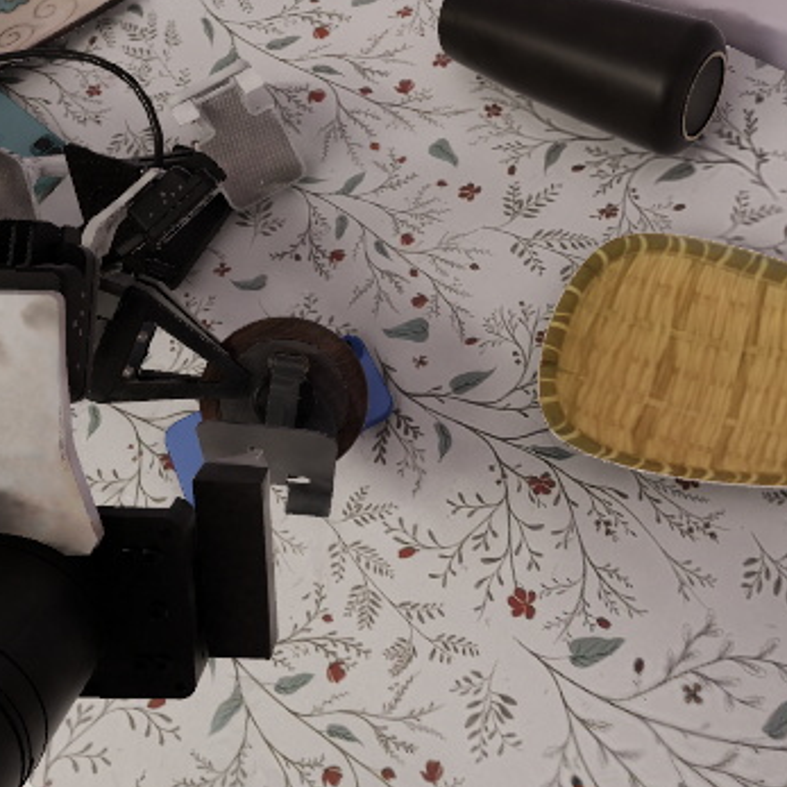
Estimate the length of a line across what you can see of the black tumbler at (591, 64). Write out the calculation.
Actual span: about 22.2 cm
Edge pixels: (438, 26), (720, 97)
Span in the image = sqrt((720 - 438)^2 + (97 - 26)^2) = 291 px
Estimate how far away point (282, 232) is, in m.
0.74
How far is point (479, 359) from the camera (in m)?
0.66
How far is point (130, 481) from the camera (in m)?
0.65
